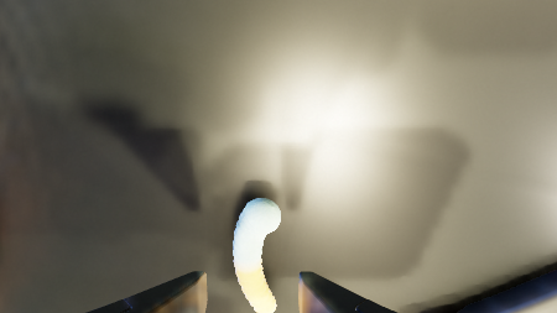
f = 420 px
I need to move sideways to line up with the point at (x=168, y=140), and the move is 2.4 cm left.
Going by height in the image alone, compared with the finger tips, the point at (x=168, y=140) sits higher.
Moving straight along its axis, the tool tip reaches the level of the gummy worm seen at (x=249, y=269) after 1.3 cm.
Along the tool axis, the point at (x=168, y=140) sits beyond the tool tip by 0.6 cm.
